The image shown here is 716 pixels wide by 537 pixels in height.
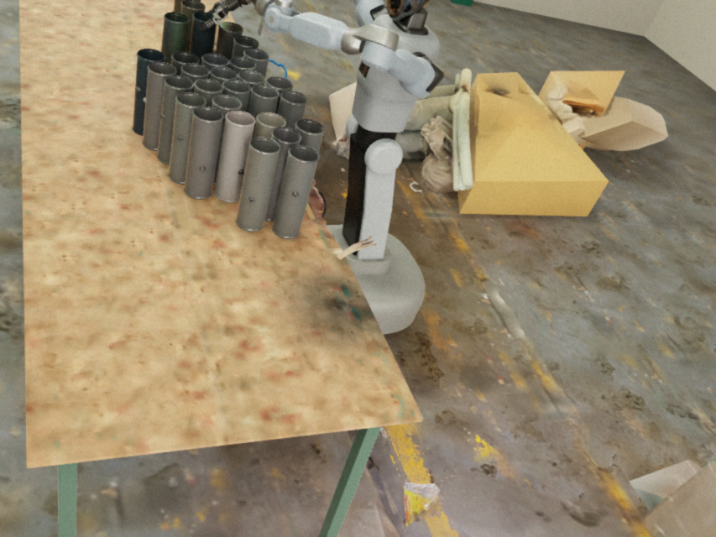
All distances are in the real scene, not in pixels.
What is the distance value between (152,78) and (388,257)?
128.8cm

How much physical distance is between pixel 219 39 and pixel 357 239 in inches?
37.13

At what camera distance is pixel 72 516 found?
1.716 m

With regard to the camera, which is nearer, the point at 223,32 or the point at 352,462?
the point at 352,462

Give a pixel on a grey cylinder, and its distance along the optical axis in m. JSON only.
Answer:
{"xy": [253, 211], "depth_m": 2.176}

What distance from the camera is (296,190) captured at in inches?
83.88

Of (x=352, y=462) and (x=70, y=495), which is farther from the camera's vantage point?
(x=352, y=462)

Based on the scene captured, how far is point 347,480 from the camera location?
6.573 ft

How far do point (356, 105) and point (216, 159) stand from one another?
2.229 ft

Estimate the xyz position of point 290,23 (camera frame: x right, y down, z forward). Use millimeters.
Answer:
(-202, -736, 2262)

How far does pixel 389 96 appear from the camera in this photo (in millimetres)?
2634

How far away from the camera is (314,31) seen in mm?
2229

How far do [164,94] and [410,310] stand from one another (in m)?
1.414

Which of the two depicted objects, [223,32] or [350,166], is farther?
[350,166]

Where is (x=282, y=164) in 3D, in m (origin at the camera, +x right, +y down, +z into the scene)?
(-0.218, -0.299, 2.170)

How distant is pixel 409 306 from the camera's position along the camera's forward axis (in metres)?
3.170

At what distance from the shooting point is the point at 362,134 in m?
2.813

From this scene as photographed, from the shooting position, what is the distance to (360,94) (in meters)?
2.720
